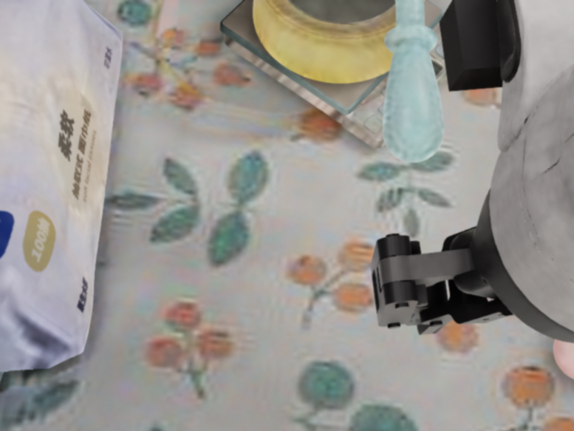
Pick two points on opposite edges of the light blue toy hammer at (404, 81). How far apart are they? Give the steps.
True size ≈ 2.5 cm
Endpoints: (387, 81), (436, 81)
Apparent size = 436 - 387 = 49 px
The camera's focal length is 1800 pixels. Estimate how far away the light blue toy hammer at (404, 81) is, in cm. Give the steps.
Depth = focal length × true size / apparent size = 1800 × 2.5 / 49 = 91.8 cm
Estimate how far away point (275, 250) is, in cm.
101.4
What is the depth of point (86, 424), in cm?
95.2
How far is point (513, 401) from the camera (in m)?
0.978
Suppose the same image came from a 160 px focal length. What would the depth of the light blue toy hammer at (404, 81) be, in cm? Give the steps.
Depth = focal length × true size / apparent size = 160 × 2.5 / 49 = 8.2 cm
